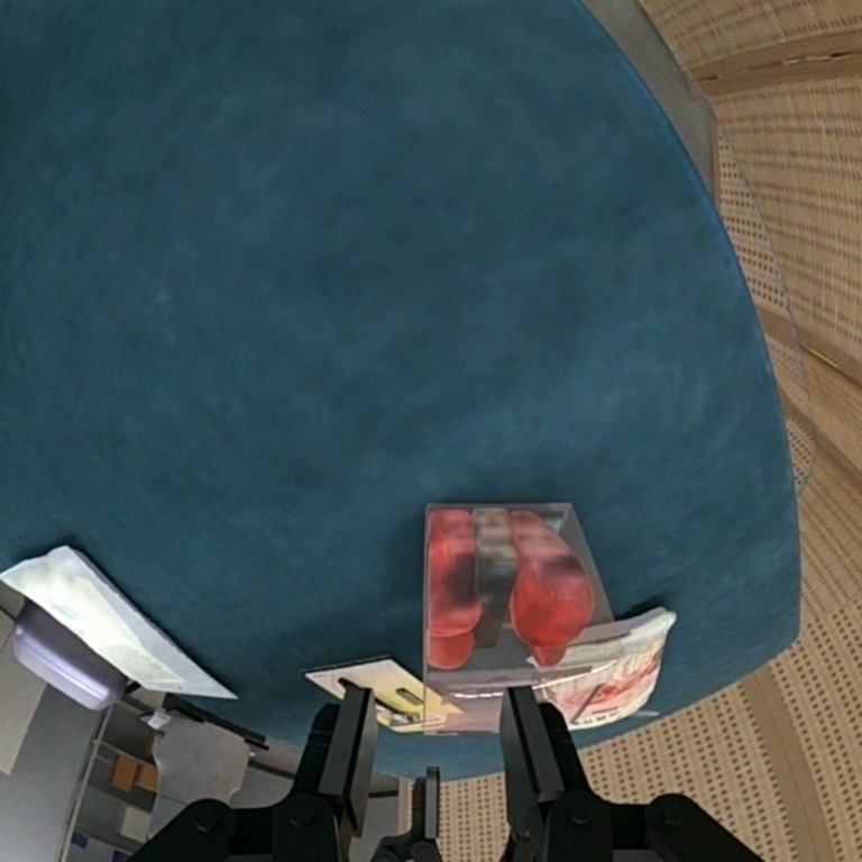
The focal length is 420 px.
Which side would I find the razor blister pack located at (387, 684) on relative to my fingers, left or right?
left
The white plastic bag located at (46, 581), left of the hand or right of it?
left
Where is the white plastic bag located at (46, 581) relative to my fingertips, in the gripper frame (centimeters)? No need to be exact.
left 35, then down 9, then forward 15
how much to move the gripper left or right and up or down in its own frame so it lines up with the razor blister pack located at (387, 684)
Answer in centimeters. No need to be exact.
left 4, then down 20
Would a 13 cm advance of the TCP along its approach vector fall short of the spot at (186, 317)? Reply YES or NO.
NO
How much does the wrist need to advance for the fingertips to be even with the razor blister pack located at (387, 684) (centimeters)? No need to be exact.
22
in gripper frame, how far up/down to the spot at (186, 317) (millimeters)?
up 115
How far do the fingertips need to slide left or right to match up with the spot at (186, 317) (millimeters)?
left 116
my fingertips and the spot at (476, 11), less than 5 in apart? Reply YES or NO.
NO
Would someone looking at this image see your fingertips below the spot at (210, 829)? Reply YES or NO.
NO
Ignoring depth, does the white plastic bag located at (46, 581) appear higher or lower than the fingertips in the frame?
higher
